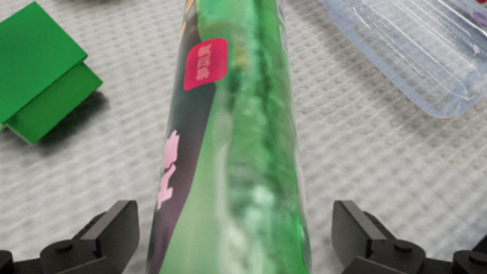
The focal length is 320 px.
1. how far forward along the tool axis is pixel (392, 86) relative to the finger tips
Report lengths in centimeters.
8.6
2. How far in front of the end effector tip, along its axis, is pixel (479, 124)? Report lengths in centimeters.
6.3
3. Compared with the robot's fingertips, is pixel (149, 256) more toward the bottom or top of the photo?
bottom
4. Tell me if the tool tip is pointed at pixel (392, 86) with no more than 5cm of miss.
no
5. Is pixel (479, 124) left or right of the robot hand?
right
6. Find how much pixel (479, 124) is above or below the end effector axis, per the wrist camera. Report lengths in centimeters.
3.3 up
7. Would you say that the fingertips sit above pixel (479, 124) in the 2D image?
no
